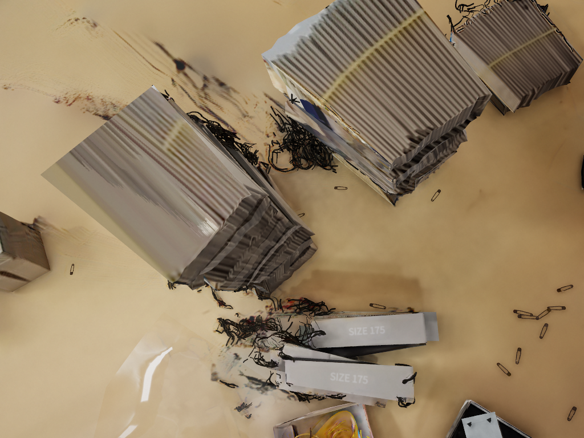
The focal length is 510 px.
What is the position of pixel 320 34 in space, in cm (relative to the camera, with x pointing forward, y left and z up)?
(39.8, -2.3, 14.5)

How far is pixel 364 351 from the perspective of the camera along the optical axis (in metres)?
0.568

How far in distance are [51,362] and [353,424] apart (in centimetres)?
40.3

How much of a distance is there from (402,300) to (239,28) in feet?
1.543

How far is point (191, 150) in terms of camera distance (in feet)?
1.267

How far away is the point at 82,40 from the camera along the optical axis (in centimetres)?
81.6

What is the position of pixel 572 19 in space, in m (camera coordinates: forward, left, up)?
(0.688, -0.380, 0.271)

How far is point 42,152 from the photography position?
76.8 cm

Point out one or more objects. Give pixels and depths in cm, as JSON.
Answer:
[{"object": "printed tag", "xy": [326, 375], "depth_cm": 53.4}, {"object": "tags", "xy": [293, 341], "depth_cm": 56.3}]

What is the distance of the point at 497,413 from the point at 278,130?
44.6cm

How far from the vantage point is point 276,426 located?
22.56 inches

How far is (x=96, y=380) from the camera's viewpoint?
2.148ft

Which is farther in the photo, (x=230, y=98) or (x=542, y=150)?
(x=230, y=98)

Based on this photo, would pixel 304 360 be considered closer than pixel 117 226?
No

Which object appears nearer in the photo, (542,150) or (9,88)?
(542,150)

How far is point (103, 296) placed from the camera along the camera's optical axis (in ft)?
2.249

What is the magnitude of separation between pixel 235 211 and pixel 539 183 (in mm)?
434

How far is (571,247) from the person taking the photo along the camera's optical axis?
0.606 meters
